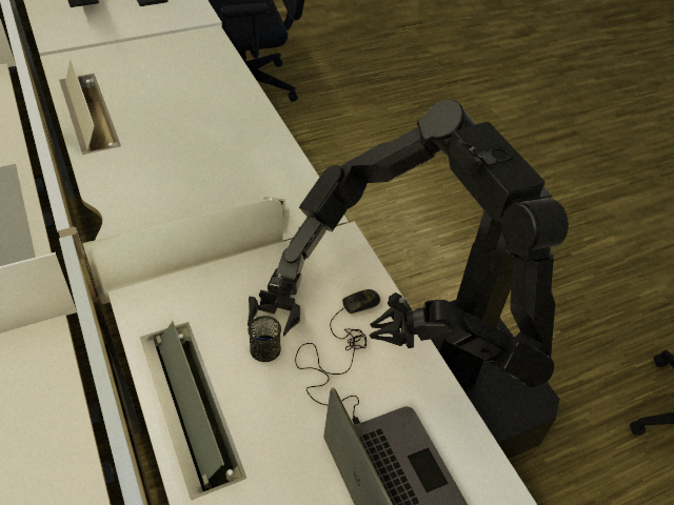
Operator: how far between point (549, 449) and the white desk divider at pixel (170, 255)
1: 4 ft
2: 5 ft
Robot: 2: 5 ft
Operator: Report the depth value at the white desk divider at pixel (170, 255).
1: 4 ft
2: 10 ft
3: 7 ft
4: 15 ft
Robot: 3: 7 ft
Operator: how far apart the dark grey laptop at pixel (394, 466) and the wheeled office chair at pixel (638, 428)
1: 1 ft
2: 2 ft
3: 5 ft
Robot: 3: 5 ft
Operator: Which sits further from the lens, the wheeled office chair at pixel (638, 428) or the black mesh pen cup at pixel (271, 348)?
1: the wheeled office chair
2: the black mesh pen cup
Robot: 1: the wheeled office chair
